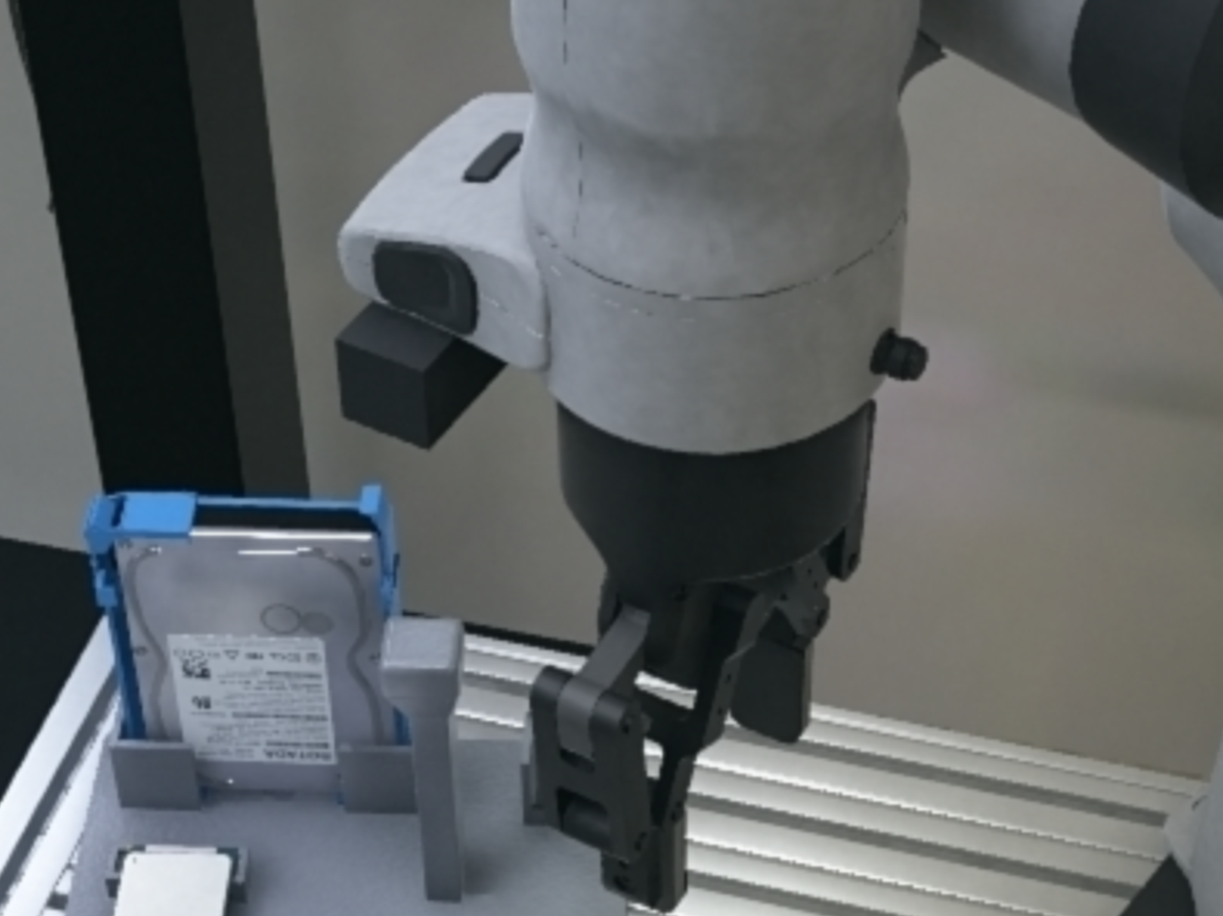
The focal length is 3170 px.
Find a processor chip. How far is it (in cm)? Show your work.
Location: (174, 908)
Edges: (118, 895), (228, 902)
Size in pixels = √((228 - 118)² + (902 - 895)²) = 110 px
Real size ≈ 4.4 cm
Depth = focal length × real size / size in pixels = 3170 × 4.4 / 110 = 126.8 cm
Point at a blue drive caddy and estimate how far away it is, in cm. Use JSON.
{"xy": [221, 663], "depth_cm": 123.8}
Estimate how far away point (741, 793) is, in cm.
129.2
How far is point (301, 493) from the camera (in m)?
2.201
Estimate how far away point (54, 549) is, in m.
2.566
